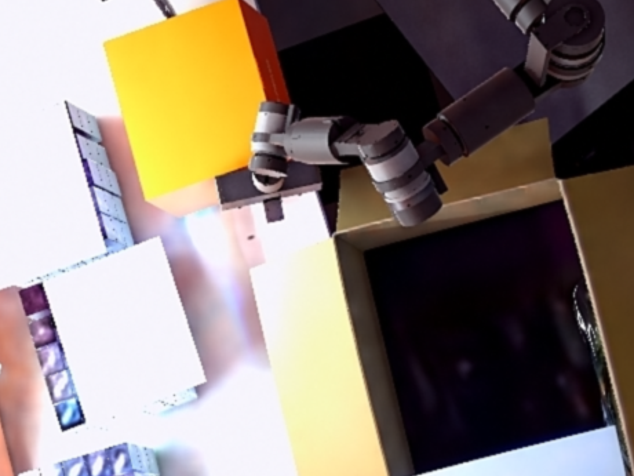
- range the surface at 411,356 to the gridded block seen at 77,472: 0.54m
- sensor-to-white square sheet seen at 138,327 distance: 4.51m
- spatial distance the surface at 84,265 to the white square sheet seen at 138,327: 0.13m
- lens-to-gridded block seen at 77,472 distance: 4.51m
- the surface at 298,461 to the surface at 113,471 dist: 0.30m
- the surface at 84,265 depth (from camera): 4.55m
